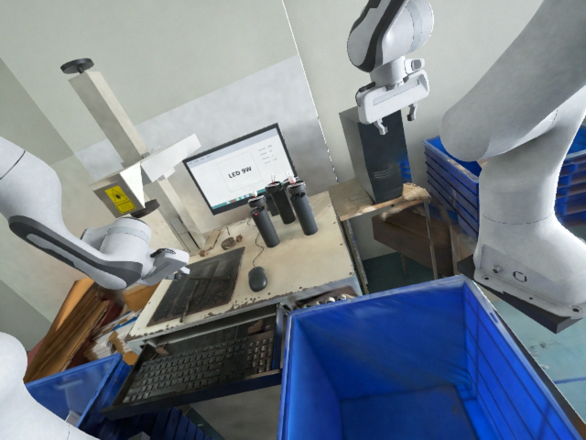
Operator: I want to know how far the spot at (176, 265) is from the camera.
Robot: ~76.3 centimetres
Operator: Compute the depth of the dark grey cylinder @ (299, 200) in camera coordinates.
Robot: ~92.5 centimetres
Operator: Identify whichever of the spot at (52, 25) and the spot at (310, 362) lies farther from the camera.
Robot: the spot at (52, 25)
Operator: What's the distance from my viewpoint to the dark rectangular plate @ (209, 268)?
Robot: ~104.8 centimetres
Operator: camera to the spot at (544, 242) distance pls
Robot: ~46.3 centimetres
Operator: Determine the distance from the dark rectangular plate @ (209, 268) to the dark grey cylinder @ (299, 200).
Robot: ~46.5 centimetres
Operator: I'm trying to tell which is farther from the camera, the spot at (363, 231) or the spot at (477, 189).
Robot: the spot at (363, 231)
